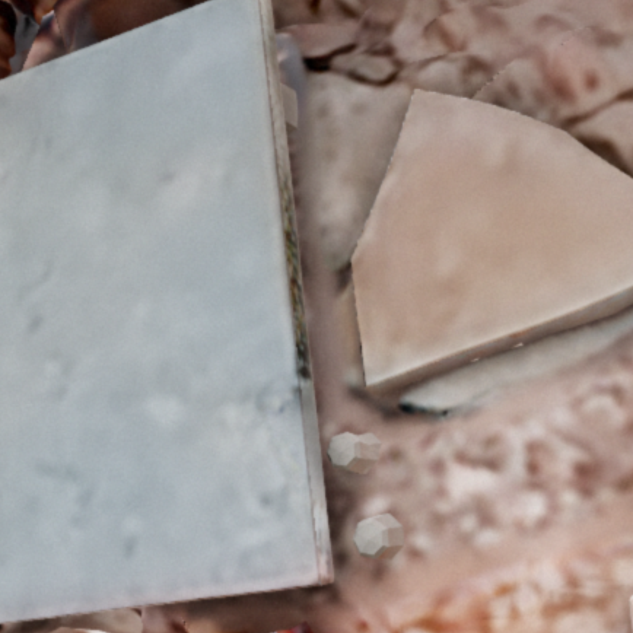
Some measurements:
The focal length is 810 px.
<question>If I'm looking through this camera, how far away is pixel (x=127, y=305)?</question>
<answer>18 cm</answer>
<question>Pixel (x=263, y=525) or pixel (x=102, y=177), farther from camera?</question>
<answer>pixel (x=102, y=177)</answer>
<question>Which object, pixel (x=120, y=137) or pixel (x=286, y=457), has more distance to the camera?</question>
<answer>pixel (x=120, y=137)</answer>
<question>camera to pixel (x=85, y=349) distance pls</question>
<answer>18 cm</answer>
<question>Report the depth value at pixel (x=403, y=164).</question>
<answer>17 cm</answer>
